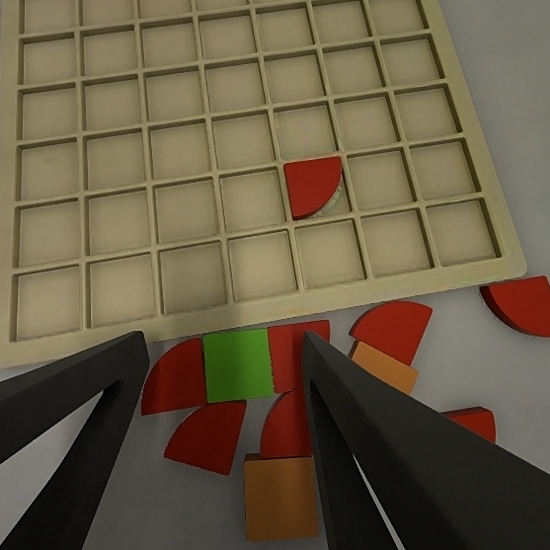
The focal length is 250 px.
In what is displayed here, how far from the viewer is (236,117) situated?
4.51 inches

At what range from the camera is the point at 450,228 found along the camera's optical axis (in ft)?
0.363

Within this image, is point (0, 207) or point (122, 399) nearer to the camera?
point (122, 399)

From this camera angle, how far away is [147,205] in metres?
0.103

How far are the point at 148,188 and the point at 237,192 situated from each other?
0.123ft

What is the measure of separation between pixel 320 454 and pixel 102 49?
0.188m

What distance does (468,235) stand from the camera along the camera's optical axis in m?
0.111

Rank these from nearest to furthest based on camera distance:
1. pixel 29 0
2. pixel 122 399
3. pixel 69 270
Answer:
pixel 122 399 → pixel 69 270 → pixel 29 0

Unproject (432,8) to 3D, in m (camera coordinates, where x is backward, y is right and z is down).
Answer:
(-0.127, 0.077, -0.131)

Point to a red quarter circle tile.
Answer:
(392, 338)

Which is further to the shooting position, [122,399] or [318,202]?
[318,202]

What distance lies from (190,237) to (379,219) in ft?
0.265

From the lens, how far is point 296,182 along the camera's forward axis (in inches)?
4.16

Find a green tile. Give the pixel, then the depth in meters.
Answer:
(244,361), 0.095 meters

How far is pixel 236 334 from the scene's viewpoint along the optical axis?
0.097 meters

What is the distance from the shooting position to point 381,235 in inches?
4.28

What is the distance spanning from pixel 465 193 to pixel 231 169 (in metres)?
0.102

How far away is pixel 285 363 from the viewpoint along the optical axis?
3.77 inches

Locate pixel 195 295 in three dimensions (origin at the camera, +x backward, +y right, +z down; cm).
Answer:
(-10.1, -3.3, 0.8)

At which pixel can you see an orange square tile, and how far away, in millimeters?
(270, 499), 88 millimeters
